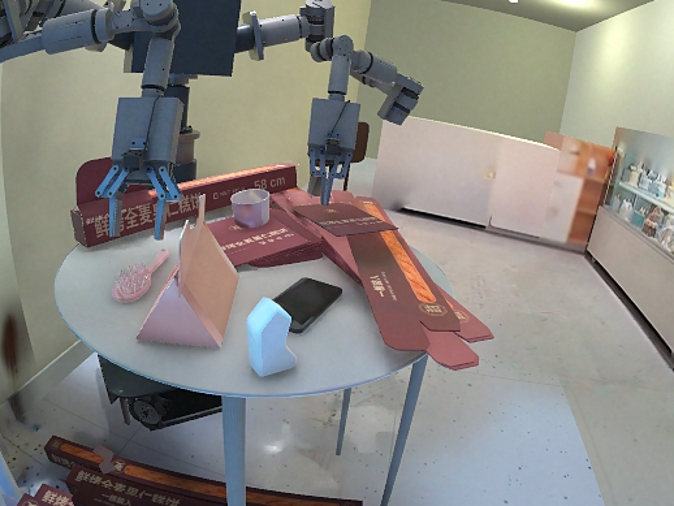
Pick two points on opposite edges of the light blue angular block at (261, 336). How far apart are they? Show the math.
Real span ≈ 4.3 cm
Edges: (247, 339), (287, 333)
Span in the image = √((287 − 247)² + (339 − 333)²) = 40 px
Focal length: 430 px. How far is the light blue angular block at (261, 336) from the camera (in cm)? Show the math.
Distance = focal length × real span / span in the image = 430 × 4.3 / 40 = 46.2 cm
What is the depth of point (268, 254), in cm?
70.7
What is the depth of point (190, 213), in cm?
84.5
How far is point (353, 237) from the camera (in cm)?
80.0
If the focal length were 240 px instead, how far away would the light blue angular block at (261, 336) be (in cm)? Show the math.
Distance = focal length × real span / span in the image = 240 × 4.3 / 40 = 25.8 cm
